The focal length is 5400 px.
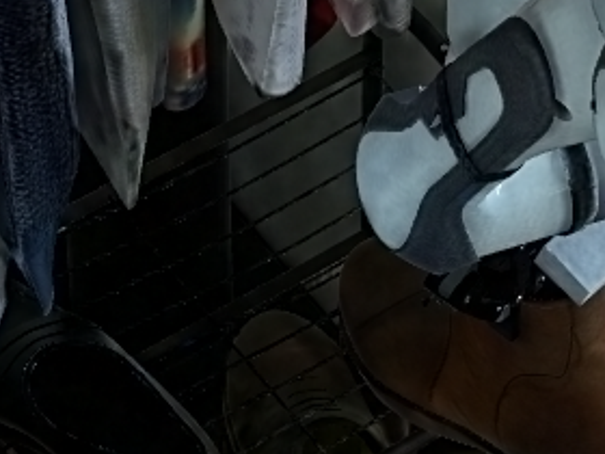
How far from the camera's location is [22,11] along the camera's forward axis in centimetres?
294.1

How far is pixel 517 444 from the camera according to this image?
3.255 meters

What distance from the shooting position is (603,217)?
2914mm

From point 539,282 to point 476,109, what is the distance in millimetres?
414

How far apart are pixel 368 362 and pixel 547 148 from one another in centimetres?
64.2

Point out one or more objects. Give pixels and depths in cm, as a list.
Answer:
- dark shoe (46, 385): 351.3 cm
- navy shirt (24, 44): 296.5 cm

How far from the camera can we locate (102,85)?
10.121 feet

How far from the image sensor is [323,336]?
375.9 centimetres

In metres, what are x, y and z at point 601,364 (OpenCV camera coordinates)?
(0.177, 0.081, 3.192)

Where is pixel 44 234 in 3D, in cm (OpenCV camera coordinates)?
(-14.8, 0.4, 308.7)

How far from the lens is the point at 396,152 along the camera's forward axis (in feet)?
9.382

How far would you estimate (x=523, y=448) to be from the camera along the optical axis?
10.674 feet

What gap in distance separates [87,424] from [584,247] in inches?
22.74

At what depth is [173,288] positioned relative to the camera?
4.033 m

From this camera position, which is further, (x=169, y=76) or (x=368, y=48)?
(x=368, y=48)

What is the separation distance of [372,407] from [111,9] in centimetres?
77.9
